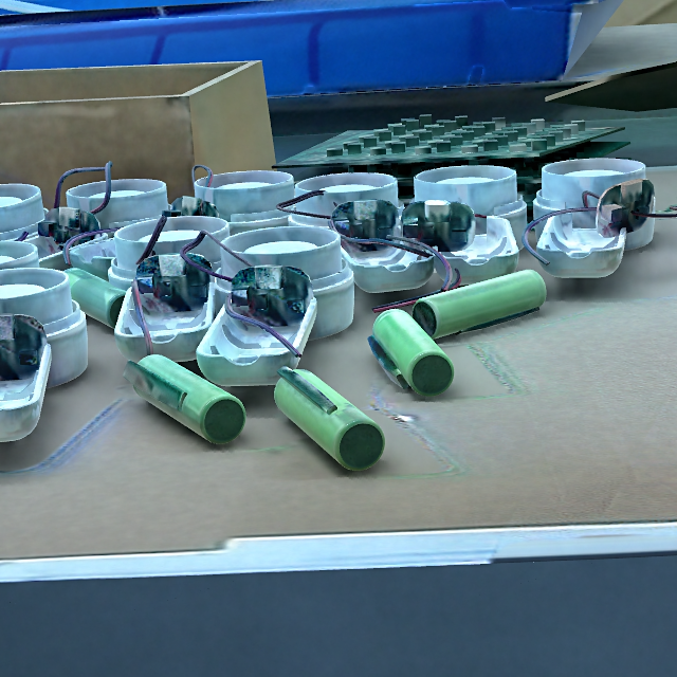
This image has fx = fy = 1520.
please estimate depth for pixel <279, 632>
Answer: Approximately 33.8 cm
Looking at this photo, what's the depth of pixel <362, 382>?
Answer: Approximately 45.7 cm
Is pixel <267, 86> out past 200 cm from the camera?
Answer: No
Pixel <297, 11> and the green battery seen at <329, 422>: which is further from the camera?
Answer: Pixel <297, 11>
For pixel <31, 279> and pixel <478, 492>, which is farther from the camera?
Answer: Pixel <31, 279>
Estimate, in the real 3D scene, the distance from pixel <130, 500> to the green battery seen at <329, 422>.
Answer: Approximately 5.4 cm
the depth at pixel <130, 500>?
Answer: Approximately 37.8 cm
